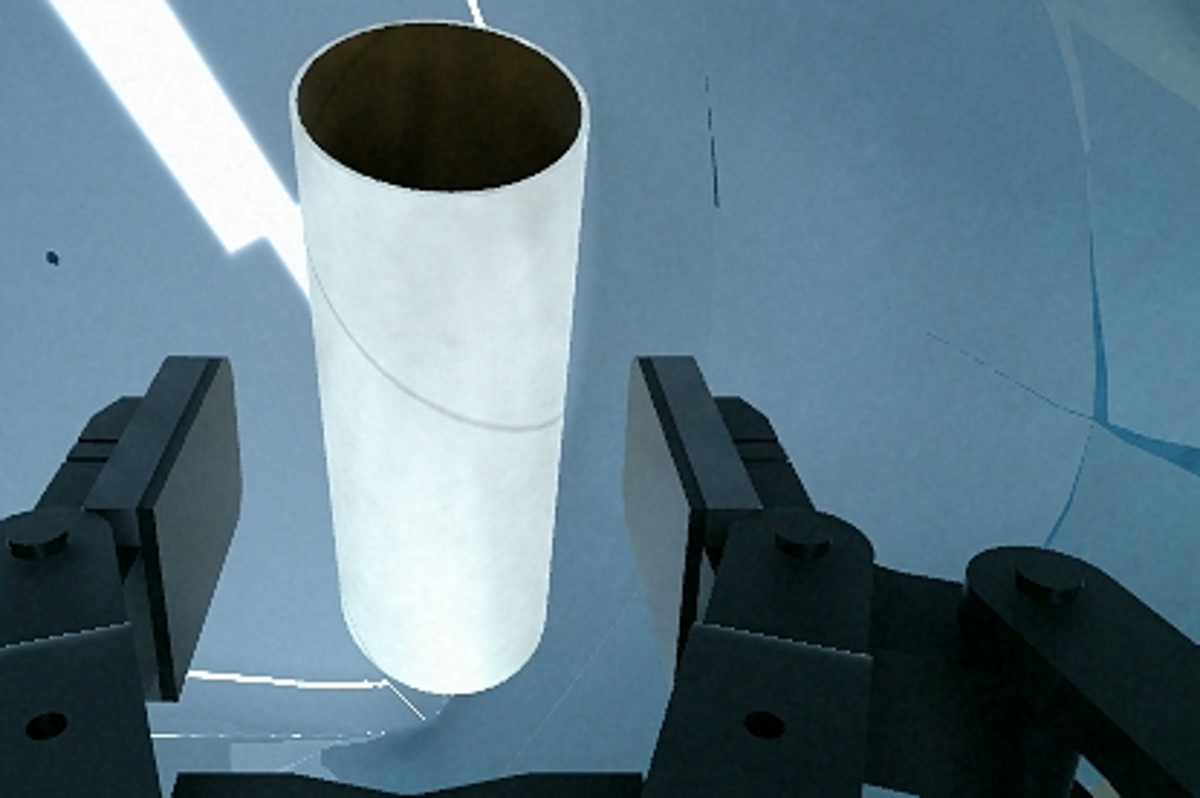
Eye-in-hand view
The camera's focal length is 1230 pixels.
length (the white cardboard tube) (metres):
0.11
the white cardboard tube distance from viewpoint (metres):
0.19
width across the white cardboard tube (metres):
0.04
